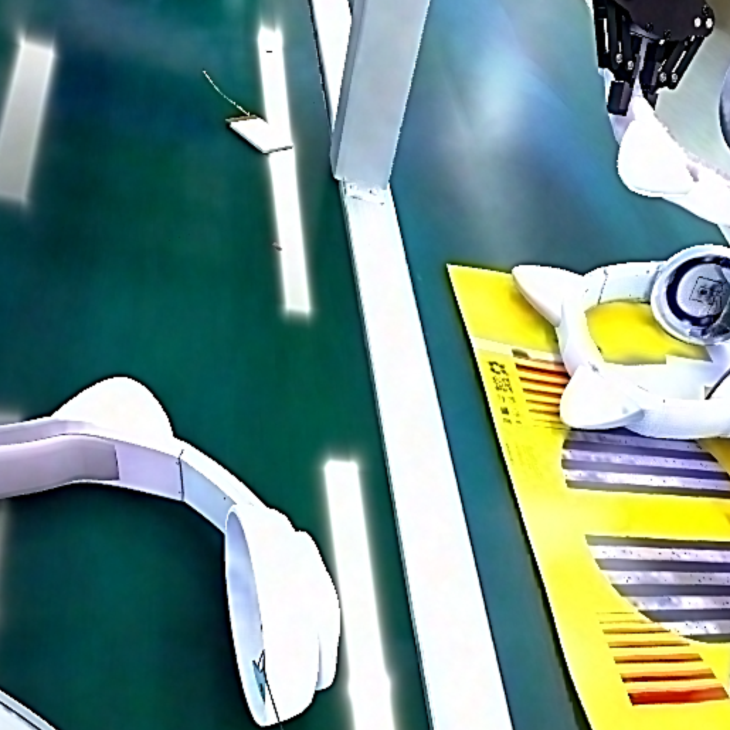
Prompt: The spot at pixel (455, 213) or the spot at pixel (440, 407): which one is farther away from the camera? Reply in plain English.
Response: I think the spot at pixel (455, 213).

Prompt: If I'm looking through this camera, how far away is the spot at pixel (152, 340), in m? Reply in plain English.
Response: About 0.519 m.

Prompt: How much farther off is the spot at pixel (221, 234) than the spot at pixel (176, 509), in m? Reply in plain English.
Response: Estimated 0.191 m.

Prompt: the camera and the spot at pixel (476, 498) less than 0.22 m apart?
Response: No

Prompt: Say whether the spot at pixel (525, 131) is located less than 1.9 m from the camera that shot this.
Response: Yes

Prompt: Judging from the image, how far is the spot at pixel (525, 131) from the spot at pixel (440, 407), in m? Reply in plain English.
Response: About 0.478 m.

